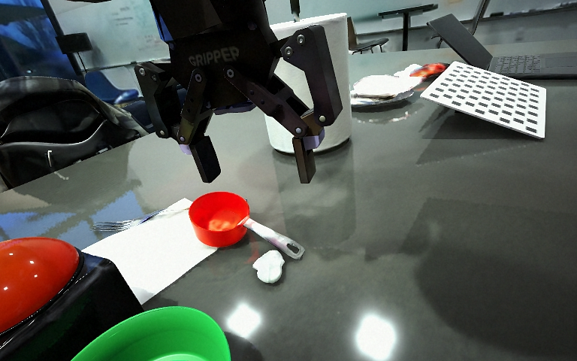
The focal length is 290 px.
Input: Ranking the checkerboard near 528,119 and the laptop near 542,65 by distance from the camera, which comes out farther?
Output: The laptop
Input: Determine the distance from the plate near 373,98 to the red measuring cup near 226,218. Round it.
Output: Roughly 0.51 meters
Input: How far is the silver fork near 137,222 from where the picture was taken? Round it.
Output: Roughly 0.42 meters
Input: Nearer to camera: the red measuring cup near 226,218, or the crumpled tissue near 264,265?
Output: The crumpled tissue
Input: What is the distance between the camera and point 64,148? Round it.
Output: Roughly 0.76 meters
